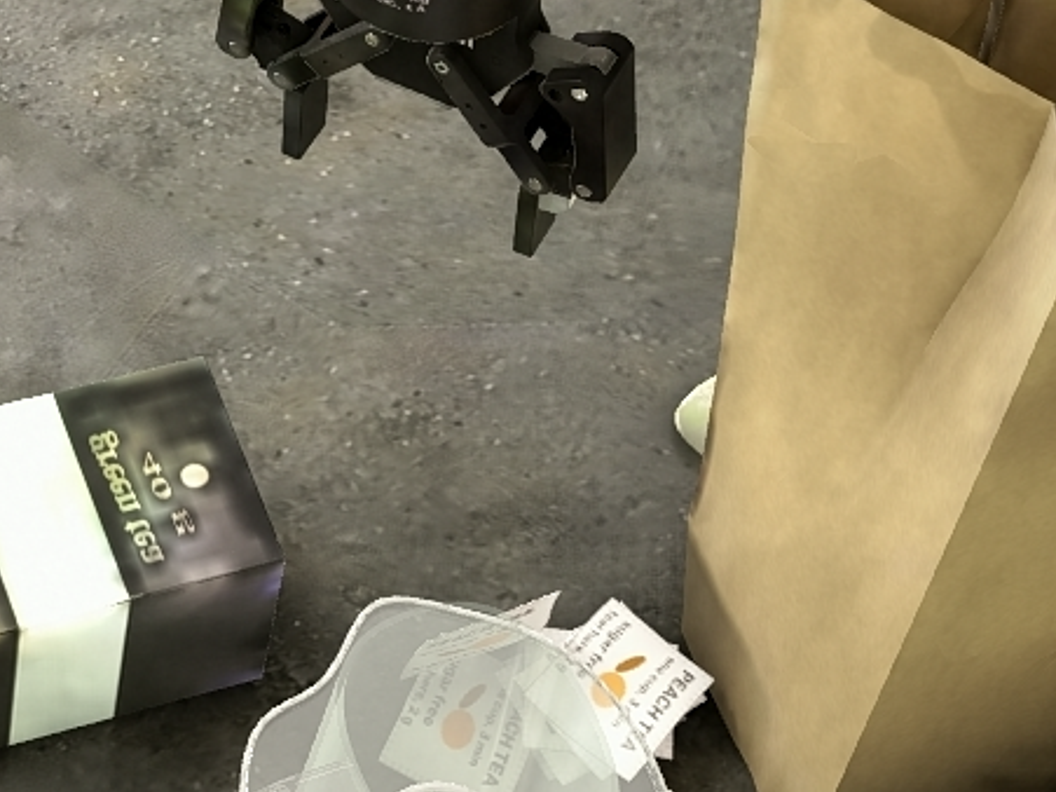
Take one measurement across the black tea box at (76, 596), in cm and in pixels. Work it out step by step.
Actual size ~ 12.0 cm
Edges: (24, 400), (109, 718)
Size in the image = sqrt((109 - 24)**2 + (718 - 400)**2) = 329 px
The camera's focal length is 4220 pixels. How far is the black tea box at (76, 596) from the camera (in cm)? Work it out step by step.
Depth = focal length * actual size / size in the image = 4220 * 12.0 / 329 = 153.9 cm
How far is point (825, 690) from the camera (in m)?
1.445
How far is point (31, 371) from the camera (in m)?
1.588
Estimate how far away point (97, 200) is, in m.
1.634
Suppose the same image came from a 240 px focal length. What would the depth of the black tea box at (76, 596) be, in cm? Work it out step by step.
Depth = focal length * actual size / size in the image = 240 * 12.0 / 329 = 8.8 cm
